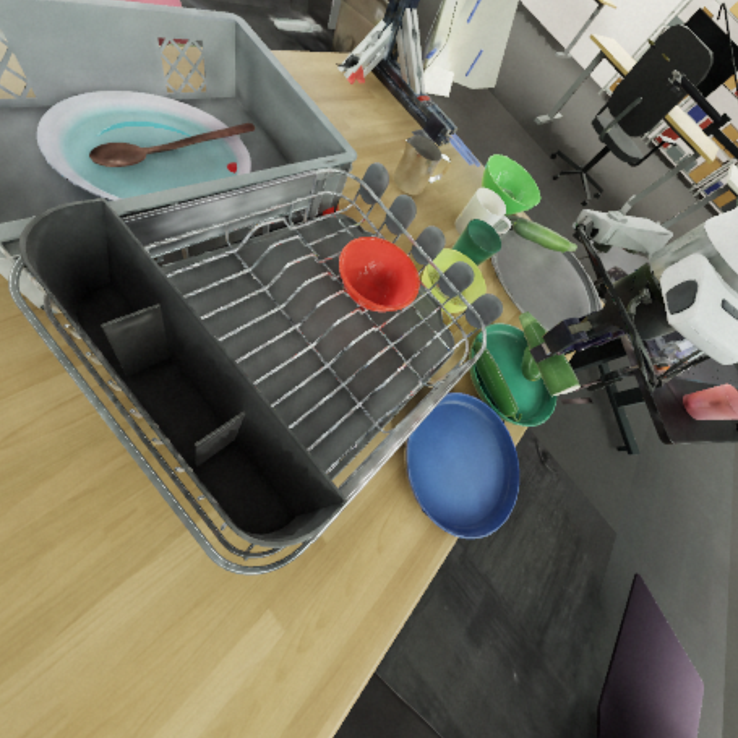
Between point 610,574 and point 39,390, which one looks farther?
point 610,574

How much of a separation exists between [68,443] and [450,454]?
415mm

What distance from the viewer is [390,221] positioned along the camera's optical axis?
43.4 centimetres

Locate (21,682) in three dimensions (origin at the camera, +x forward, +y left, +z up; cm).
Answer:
(28.8, 24.8, -22.1)

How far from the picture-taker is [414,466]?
42.9cm

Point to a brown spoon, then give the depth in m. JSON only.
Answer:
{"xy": [124, 150], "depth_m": 0.409}

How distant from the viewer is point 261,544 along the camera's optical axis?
8.53 inches

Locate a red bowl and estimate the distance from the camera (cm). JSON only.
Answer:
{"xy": [370, 283], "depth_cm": 43.6}

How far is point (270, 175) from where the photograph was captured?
0.352 meters

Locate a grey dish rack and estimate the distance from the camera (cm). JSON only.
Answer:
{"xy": [247, 203], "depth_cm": 35.8}

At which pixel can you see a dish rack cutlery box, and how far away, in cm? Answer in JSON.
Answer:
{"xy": [268, 479], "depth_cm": 31.9}

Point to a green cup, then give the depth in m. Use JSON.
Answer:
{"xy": [471, 242], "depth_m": 0.502}

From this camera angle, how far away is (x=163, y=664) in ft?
1.023

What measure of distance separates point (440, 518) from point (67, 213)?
475 mm

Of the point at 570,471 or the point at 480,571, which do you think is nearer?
the point at 480,571

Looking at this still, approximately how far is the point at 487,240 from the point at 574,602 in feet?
4.958

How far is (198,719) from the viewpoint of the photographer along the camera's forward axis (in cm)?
31.0

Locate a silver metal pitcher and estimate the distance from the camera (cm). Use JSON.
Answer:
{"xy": [412, 180], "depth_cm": 56.9}

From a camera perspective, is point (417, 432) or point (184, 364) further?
point (417, 432)

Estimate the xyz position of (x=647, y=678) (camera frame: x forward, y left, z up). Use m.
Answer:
(1.284, -1.121, -1.201)

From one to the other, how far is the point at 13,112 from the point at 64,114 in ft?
0.174

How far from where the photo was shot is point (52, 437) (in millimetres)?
329

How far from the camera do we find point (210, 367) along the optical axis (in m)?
0.277
